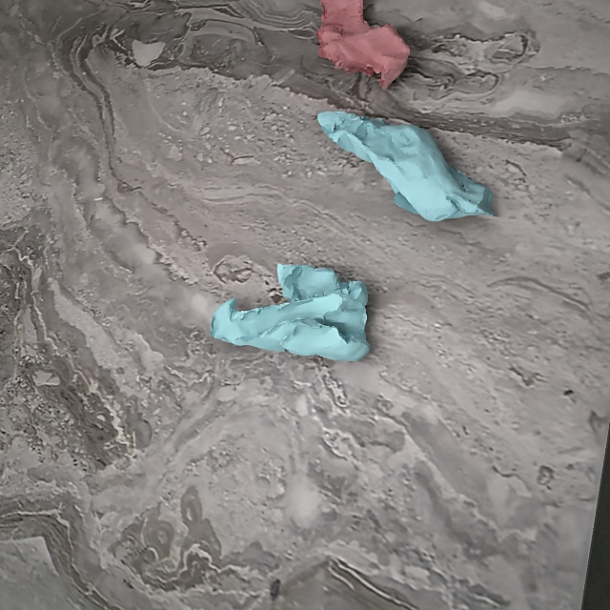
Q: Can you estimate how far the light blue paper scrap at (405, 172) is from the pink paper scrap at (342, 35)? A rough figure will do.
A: roughly 10cm
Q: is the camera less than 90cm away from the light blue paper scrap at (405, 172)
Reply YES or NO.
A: YES
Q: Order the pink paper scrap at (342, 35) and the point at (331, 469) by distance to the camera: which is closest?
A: the point at (331, 469)
